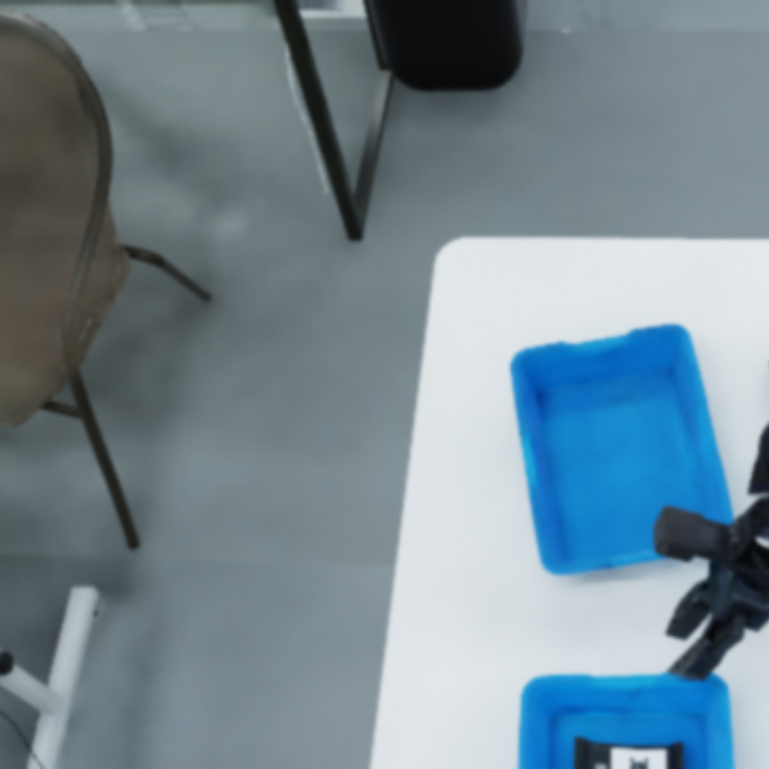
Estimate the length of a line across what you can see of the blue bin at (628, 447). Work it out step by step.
Physical size ≈ 23.9 cm
Endpoints: (525, 466), (713, 432)
Size in the image = sqrt((713 - 525)^2 + (466 - 432)^2) = 191 px
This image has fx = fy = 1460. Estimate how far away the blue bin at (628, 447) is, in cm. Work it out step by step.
Distance from the camera = focal length * physical size / size in the image = 1460 * 23.9 / 191 = 182.7 cm
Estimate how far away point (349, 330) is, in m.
2.921
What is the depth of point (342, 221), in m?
3.056
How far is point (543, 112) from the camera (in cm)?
316.9
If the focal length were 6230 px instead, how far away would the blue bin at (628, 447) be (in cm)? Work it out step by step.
Distance from the camera = focal length * physical size / size in the image = 6230 * 23.9 / 191 = 779.6 cm
